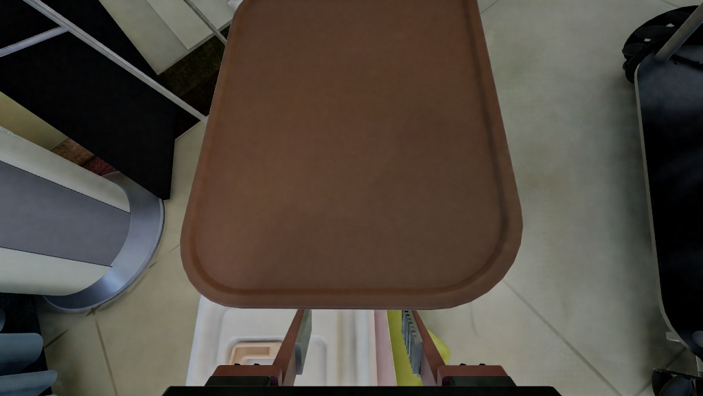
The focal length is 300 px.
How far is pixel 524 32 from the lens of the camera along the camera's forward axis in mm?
814

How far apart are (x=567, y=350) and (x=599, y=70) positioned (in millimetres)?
643

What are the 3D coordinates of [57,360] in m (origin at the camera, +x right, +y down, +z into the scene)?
(-0.705, 0.389, 0.727)

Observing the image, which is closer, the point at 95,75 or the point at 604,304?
the point at 604,304

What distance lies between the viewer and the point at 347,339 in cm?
30.7

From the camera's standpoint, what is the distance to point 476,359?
0.56 metres

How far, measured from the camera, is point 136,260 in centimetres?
75.6

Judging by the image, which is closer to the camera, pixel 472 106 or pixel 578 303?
pixel 472 106

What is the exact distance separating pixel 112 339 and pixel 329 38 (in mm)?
873

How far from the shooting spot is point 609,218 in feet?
1.97

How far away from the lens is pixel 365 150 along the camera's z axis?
16.5 centimetres

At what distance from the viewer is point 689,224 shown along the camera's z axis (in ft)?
1.49

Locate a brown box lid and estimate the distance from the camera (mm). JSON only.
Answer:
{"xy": [377, 142], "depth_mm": 165}

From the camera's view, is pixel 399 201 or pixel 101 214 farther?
pixel 101 214

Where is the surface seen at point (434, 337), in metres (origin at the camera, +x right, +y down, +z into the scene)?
(0.138, 0.232, 0.506)

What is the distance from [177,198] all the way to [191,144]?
173mm

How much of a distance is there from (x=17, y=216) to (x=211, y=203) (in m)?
0.64

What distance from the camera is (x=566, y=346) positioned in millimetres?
538
